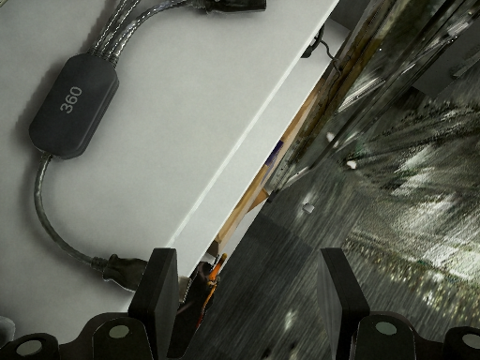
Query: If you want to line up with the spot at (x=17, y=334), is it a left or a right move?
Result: Left
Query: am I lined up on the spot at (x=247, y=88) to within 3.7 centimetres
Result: Nope
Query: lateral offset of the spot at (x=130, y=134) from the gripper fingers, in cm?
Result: 6.0 centimetres left
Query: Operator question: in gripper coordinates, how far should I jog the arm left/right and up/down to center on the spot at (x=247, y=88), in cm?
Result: 0.2 centimetres right, then 4.7 centimetres up
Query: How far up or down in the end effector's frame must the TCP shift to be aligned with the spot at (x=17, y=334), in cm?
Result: 5.6 centimetres down
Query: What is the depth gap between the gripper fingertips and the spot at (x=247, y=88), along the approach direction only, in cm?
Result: About 10.8 centimetres
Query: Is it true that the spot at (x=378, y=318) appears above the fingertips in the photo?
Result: Nope
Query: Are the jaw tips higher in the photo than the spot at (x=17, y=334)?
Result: Yep
